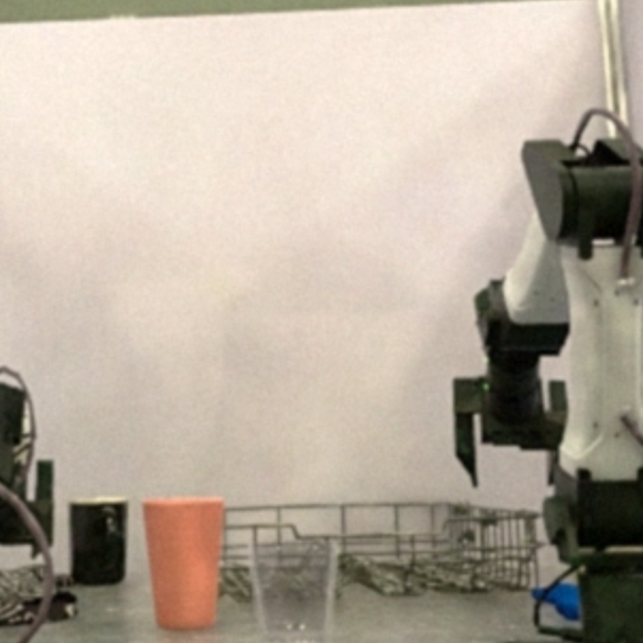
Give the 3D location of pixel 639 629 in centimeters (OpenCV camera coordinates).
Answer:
(25.4, 24.6, 89.3)

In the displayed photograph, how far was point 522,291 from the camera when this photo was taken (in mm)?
1082

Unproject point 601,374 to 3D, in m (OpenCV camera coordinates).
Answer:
(0.231, 0.043, 0.911)

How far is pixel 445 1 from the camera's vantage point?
1982 mm

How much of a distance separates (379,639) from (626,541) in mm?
261

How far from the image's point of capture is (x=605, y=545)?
36.81 inches

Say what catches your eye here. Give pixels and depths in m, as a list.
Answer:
- grey wire dish rack (229, 582): 1.478 m
- orange plastic cup (184, 582): 1.097 m
- clear cup (285, 575): 0.970 m
- black mug (90, 562): 1.462 m

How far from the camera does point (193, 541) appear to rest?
1.10 meters

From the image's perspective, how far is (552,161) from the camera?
91.8 cm

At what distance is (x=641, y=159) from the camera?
0.93m

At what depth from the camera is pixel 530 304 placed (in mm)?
1081

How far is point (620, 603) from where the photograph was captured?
89.4 centimetres
